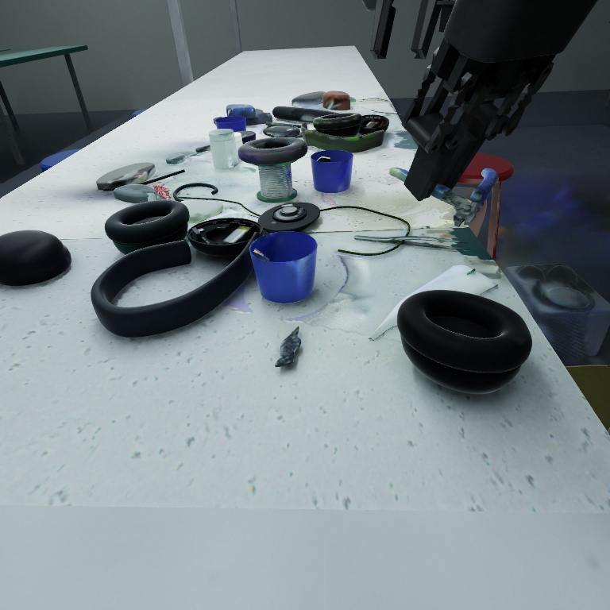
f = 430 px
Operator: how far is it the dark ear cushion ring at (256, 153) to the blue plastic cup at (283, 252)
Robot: 0.210m
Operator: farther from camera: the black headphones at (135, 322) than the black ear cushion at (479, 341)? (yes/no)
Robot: yes
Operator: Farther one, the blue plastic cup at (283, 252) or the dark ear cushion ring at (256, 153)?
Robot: the dark ear cushion ring
